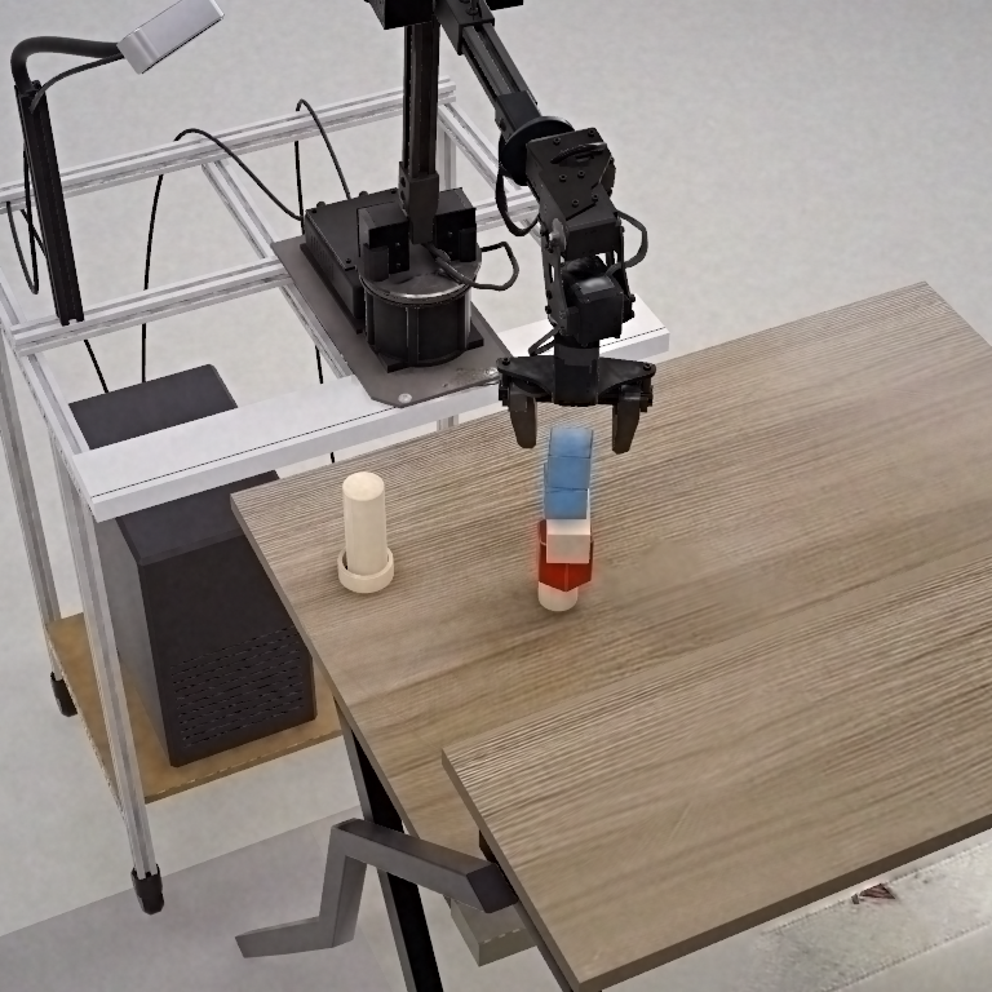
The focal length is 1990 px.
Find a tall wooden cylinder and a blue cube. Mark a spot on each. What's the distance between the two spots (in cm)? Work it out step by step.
Tall wooden cylinder: at (370, 547), depth ≈ 141.6 cm
Blue cube: at (576, 473), depth ≈ 133.0 cm
Difference in the image plane ≈ 15.3 cm
Depth difference = 141.6 − 133.0 = 8.6 cm
Straight-line distance = √(difference in the image plane² + depth difference²) = √(15.3² + 8.6²) = 17.6 cm
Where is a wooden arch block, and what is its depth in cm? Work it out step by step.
Position in the image: (568, 545)
Edges: (546, 526), (590, 526)
Size in the image = 590 − 546 = 44 px
Actual size ≈ 3.0 cm
Distance from the camera = focal length × actual size / size in the image = 1990 × 3.0 / 44 = 135.7 cm
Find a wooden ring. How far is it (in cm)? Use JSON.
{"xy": [353, 579], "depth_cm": 143.4}
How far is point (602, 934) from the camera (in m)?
1.073
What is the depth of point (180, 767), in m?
2.023
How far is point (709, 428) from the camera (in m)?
1.578
